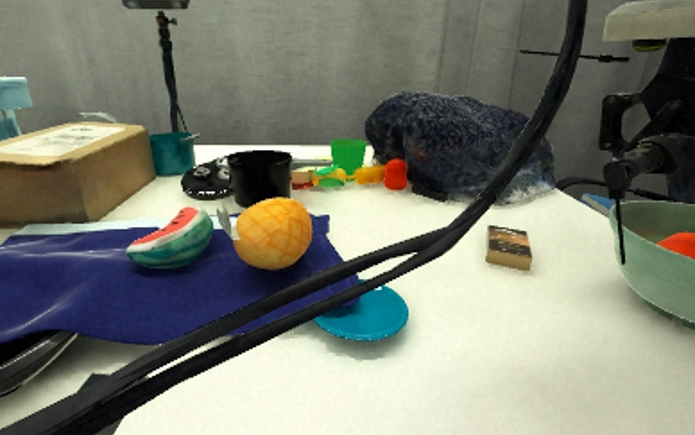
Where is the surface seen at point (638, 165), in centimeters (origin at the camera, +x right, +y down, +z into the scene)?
(13.7, -2.6, 16.7)

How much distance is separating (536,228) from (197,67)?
1.135m

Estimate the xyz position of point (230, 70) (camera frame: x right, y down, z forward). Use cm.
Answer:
(-41.7, -51.9, 110.1)

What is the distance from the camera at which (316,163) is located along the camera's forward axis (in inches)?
22.59

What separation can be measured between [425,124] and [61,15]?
4.205ft

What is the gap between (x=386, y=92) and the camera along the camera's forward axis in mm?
1170

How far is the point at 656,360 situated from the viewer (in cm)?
31.7

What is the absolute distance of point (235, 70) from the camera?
1106mm

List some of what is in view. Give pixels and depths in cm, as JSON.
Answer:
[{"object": "green cup", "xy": [351, 154], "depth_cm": 67.0}, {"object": "brown cardboard box", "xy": [38, 176], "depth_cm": 44.5}, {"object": "teal toy pot", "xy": [180, 153], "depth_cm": 69.4}, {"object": "orange toy fruit", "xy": [287, 233], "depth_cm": 35.2}, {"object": "black saucepan", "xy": [269, 179], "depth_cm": 53.7}]

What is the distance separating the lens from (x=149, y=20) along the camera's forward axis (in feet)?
3.329

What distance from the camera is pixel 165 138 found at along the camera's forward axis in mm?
758

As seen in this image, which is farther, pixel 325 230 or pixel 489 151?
pixel 489 151

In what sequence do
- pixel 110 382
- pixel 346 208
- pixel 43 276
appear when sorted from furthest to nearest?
pixel 346 208, pixel 43 276, pixel 110 382

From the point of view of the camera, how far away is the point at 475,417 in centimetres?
25.9

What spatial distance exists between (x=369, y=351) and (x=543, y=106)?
0.235 metres

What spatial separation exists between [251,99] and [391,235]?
90.5 centimetres

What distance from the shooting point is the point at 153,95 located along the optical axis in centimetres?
112.4
